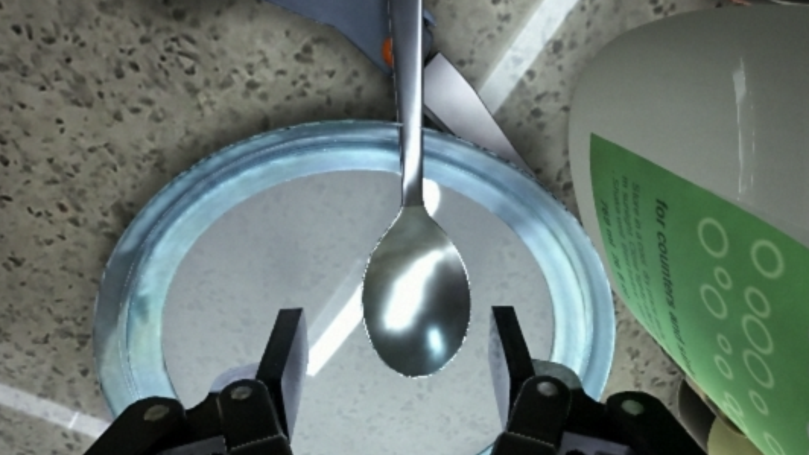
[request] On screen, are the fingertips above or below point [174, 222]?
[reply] below
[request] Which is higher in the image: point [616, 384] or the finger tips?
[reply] the finger tips
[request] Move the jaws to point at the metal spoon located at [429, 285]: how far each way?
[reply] right by 0.4 inches / up by 0.1 inches
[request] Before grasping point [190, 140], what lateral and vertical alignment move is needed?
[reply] left by 2.6 inches / up by 2.2 inches
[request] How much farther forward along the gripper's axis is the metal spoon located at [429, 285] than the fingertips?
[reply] approx. 0.9 inches
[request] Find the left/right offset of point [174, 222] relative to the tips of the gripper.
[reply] left by 2.8 inches
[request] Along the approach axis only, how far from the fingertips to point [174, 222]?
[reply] approx. 0.4 inches
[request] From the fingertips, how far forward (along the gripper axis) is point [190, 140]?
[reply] approx. 0.8 inches
